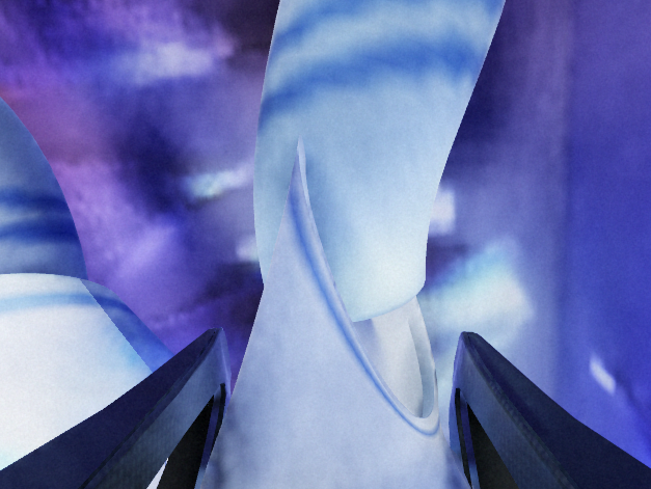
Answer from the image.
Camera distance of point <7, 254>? 5.2 inches
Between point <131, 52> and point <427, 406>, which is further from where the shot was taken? point <131, 52>
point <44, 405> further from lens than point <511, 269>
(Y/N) N
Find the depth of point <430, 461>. 2.6 inches
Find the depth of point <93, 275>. 9.1 inches
